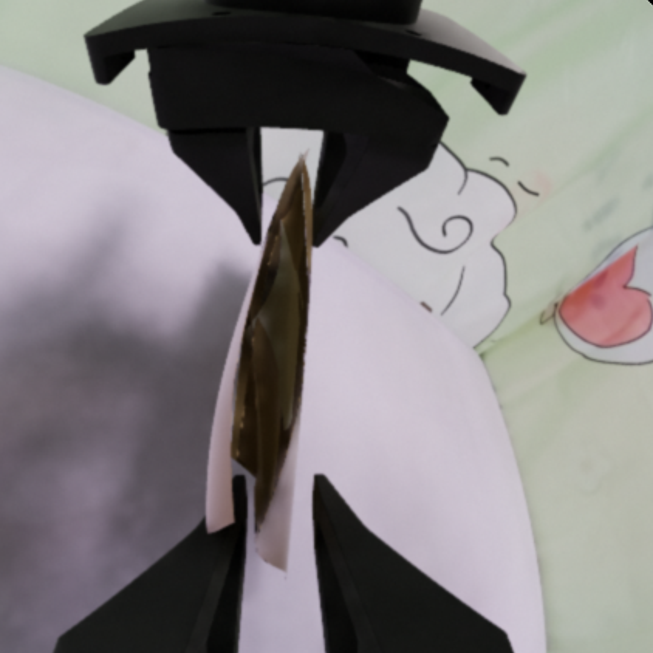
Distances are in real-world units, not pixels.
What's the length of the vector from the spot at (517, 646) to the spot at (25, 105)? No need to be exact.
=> 31 in
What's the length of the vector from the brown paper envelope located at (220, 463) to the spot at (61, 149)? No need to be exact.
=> 11 in
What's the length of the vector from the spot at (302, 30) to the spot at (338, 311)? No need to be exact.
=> 12 in
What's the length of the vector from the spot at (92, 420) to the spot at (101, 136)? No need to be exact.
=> 10 in
